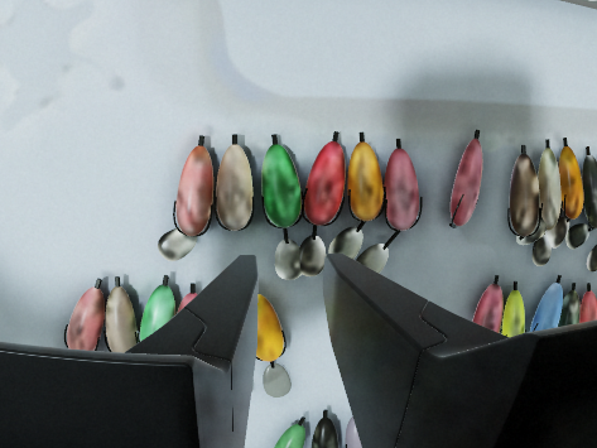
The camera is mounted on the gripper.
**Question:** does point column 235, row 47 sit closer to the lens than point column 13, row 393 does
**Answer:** no

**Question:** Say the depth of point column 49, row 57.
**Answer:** 172 mm

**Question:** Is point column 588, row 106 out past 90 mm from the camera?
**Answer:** yes

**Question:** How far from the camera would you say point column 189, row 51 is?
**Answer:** 180 mm

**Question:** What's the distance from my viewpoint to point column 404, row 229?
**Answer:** 196 mm

